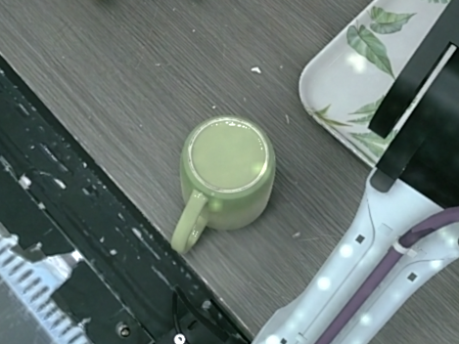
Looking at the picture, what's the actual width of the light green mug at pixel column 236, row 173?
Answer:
About 82 mm.
